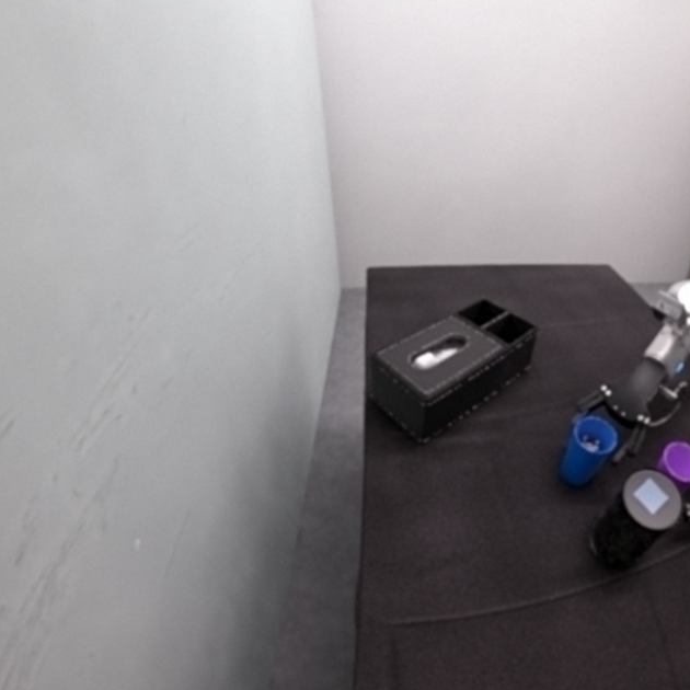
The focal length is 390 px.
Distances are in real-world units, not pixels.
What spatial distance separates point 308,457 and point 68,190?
126.3 centimetres

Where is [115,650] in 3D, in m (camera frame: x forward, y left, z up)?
(0.295, 0.252, -0.358)

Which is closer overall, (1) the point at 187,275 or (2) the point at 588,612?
(2) the point at 588,612

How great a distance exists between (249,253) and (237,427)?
0.365 m

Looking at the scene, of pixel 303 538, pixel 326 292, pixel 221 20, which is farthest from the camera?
pixel 326 292

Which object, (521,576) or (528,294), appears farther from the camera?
(528,294)

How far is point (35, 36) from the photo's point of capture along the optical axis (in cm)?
18.2

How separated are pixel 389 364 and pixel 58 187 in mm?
464

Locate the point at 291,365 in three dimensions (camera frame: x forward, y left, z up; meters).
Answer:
(1.182, 0.162, -0.063)

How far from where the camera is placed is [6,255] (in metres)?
0.217

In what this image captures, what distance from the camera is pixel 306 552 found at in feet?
3.727

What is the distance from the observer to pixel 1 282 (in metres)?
0.216

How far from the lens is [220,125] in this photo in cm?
60.9

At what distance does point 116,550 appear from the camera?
34.2 centimetres

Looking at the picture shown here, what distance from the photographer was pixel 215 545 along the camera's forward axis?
0.594 metres

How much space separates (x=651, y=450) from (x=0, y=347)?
31.32 inches

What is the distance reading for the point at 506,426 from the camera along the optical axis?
555 millimetres
